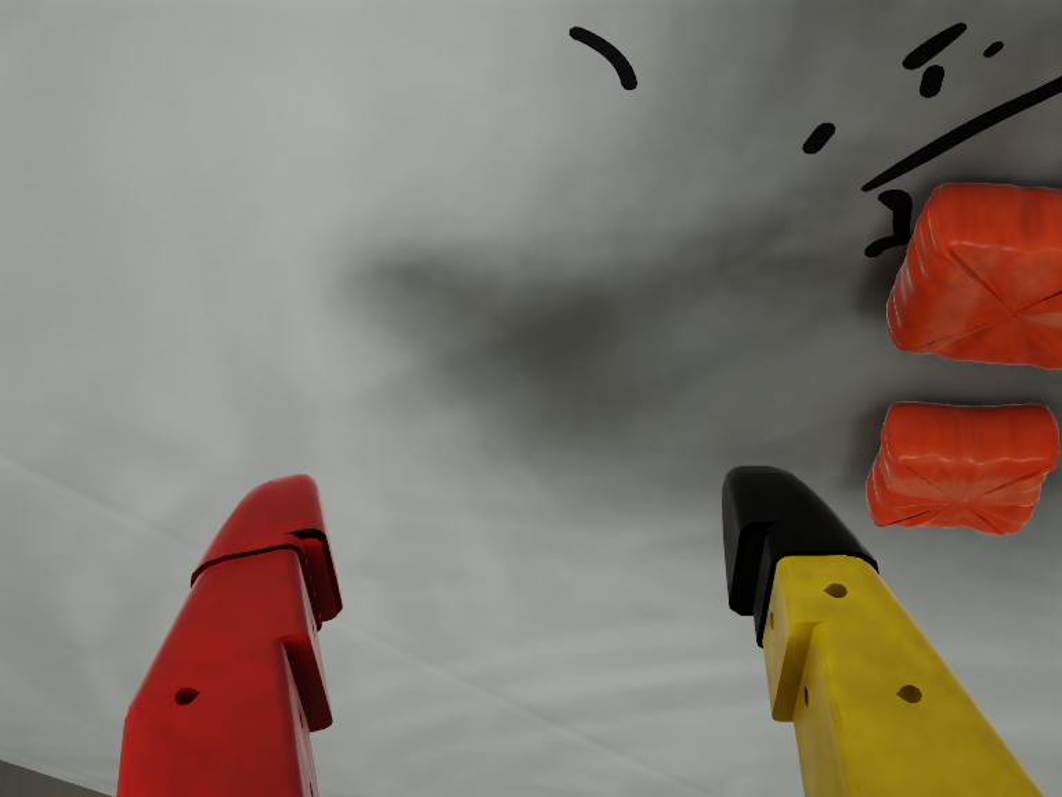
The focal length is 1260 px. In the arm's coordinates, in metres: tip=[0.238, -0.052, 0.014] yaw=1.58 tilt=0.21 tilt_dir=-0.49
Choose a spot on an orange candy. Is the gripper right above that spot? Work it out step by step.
Orange candy: at (997, 487)
Where the gripper would land: (604, 181)
Gap right in the picture ≈ 0.052 m
Gap up in the picture ≈ -0.039 m
Picture right, in the arm's axes = (cos(yaw), sin(yaw)) = (cos(1.58), sin(1.58)) = (-0.009, 1.000)
Picture up, in the arm's axes = (-sin(yaw), cos(yaw)) = (-1.000, -0.009)
Move = gap right * picture right + gap up * picture up = 0.052 * (-0.009, 1.000) + (-0.039) * (-1.000, -0.009) = (0.039, 0.052) m
Goal = tip + move = (0.238, -0.052) + (0.039, 0.052) = (0.277, 0.000) m
Distance to move = sqrt(0.039^2 + 0.052^2) = 0.065 m
Lined up (within 0.02 m)? 0.065 >= 0.02, so no
